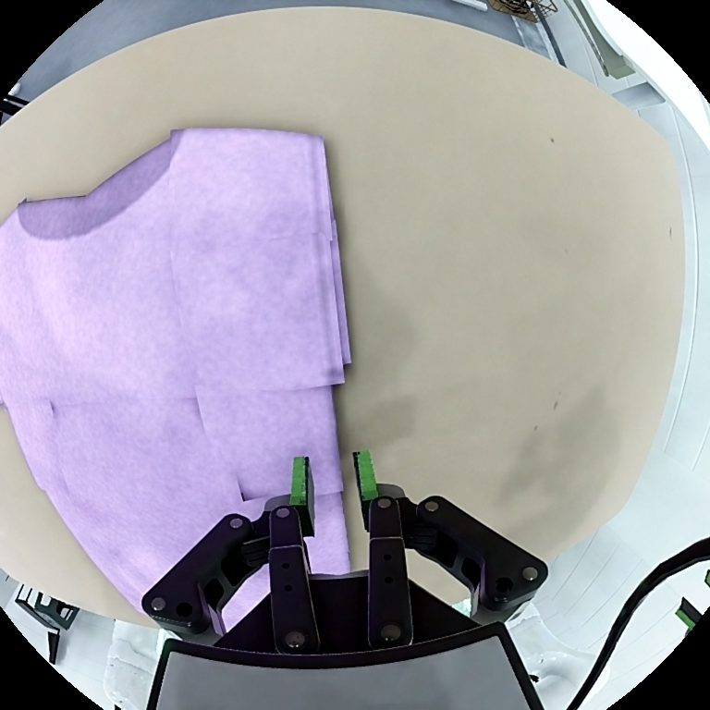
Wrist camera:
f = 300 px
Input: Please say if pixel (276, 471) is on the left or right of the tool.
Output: left
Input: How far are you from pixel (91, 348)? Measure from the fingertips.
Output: 0.161 metres
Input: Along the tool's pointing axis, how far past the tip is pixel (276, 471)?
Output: 0.011 metres
